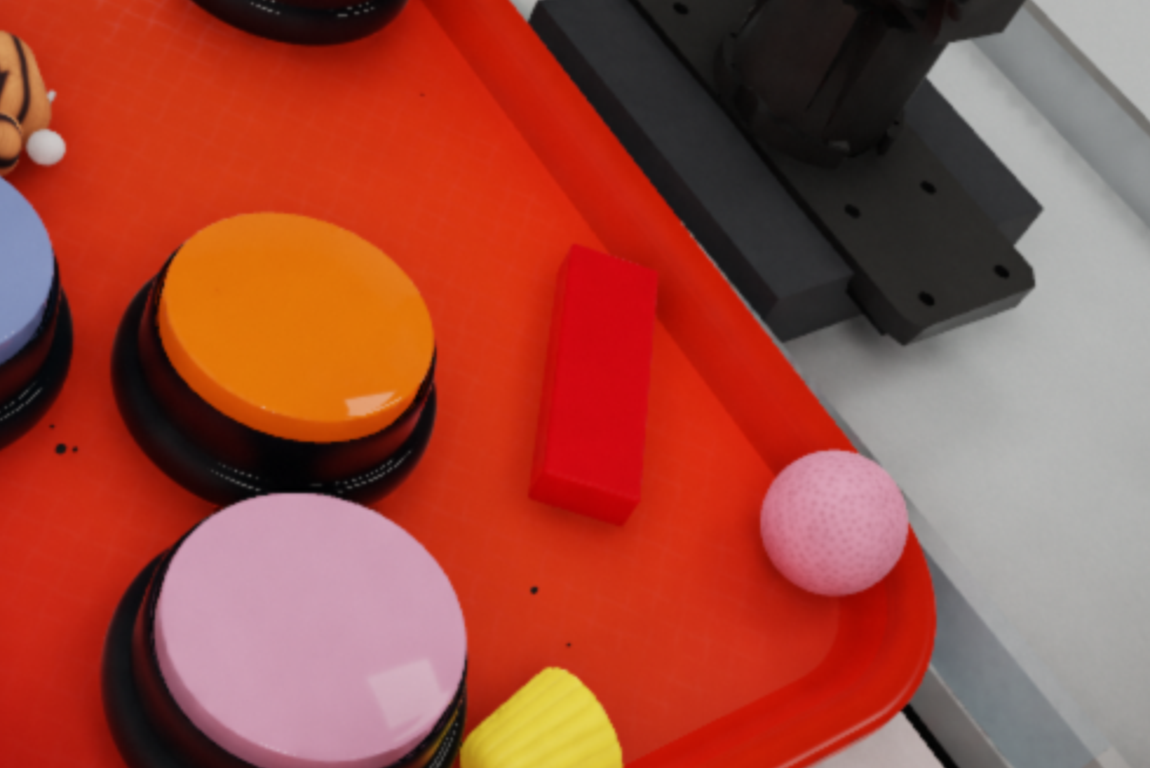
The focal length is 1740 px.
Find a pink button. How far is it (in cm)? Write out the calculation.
Position in the image: (242, 717)
Opposite edges: (99, 676), (466, 676)
Apparent size = 466 - 99 = 367 px
True size ≈ 8.3 cm
Distance = focal length · true size / apparent size = 1740 · 8.3 / 367 = 39.4 cm
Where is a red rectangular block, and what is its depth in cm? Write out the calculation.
Position in the image: (587, 468)
Opposite edges: (542, 378), (649, 391)
Apparent size = √((649 - 542)² + (391 - 378)²) = 108 px
True size ≈ 3.1 cm
Distance = focal length · true size / apparent size = 1740 · 3.1 / 108 = 49.9 cm
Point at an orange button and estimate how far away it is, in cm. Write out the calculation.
Position in the image: (322, 344)
Opposite edges: (110, 361), (436, 361)
Apparent size = 436 - 110 = 326 px
True size ≈ 8.3 cm
Distance = focal length · true size / apparent size = 1740 · 8.3 / 326 = 44.3 cm
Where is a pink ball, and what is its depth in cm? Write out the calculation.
Position in the image: (808, 536)
Opposite edges: (760, 523), (907, 523)
Apparent size = 907 - 760 = 147 px
True size ≈ 3.9 cm
Distance = focal length · true size / apparent size = 1740 · 3.9 / 147 = 46.2 cm
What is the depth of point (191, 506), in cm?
43.8
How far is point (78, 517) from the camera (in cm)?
42.5
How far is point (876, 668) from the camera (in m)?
0.469
